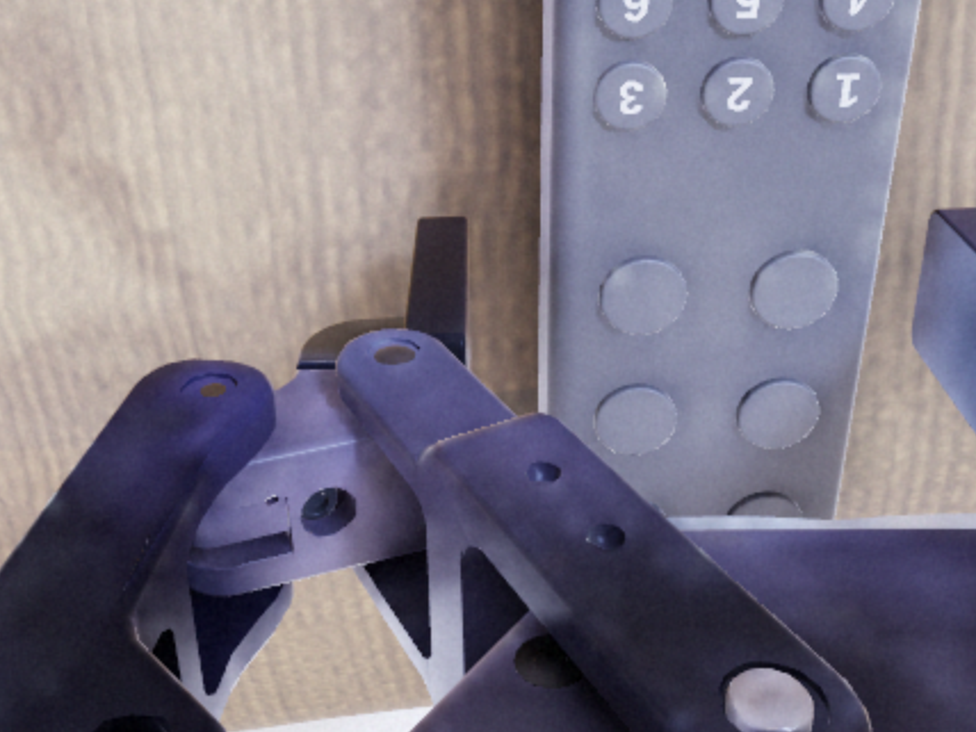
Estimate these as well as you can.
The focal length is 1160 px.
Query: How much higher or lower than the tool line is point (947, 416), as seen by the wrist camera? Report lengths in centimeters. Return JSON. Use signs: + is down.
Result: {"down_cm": 3.4}
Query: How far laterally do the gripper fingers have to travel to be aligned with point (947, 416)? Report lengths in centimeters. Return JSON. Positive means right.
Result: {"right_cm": 4.8}
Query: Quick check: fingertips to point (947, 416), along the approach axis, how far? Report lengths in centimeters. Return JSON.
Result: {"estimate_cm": 1.1}
